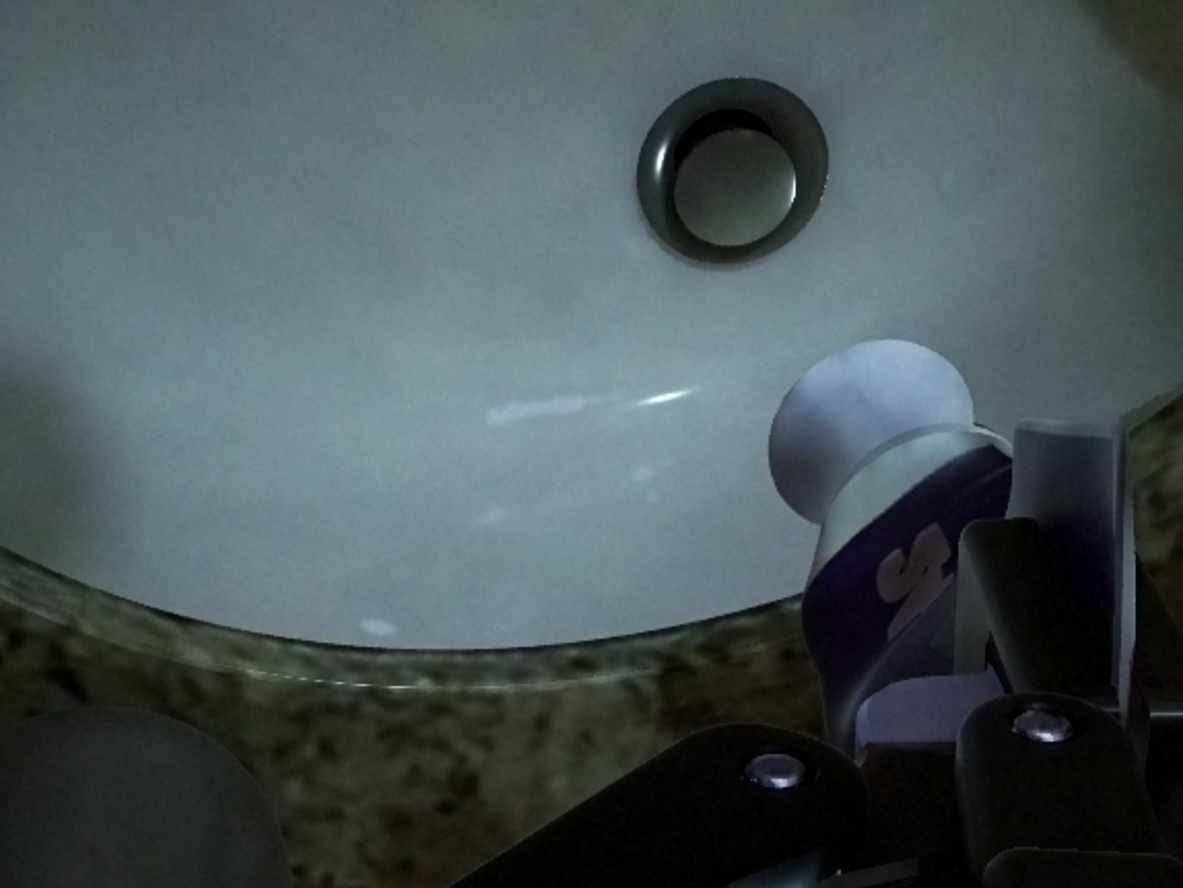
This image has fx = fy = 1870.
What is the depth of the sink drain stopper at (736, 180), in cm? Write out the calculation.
Real span: about 3.6 cm
Endpoints: (715, 242), (754, 130)
Span in pixels = sqrt((754 - 715)^2 + (242 - 130)^2) = 119 px
Distance = focal length * real span / span in pixels = 1870 * 3.6 / 119 = 56.6 cm
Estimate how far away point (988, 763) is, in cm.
12.1
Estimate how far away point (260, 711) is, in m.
0.45
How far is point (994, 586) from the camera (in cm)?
15.5
